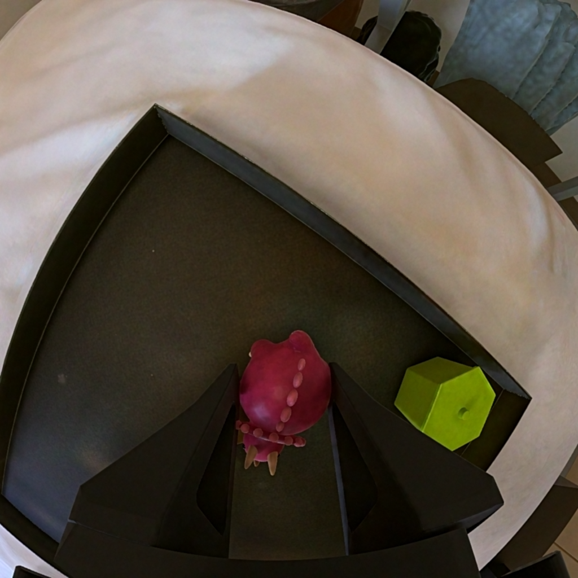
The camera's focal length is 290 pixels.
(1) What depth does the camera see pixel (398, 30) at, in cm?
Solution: Somewhere near 36.0cm.
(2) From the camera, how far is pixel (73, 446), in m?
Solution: Looks like 0.149m.
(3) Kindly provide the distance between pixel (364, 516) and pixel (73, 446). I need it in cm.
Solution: Approximately 20.4cm.
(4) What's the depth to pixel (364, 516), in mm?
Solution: It's 72mm away.
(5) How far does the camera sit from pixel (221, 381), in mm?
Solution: 88mm, roughly.
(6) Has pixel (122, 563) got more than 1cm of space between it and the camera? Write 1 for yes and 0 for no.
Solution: 1
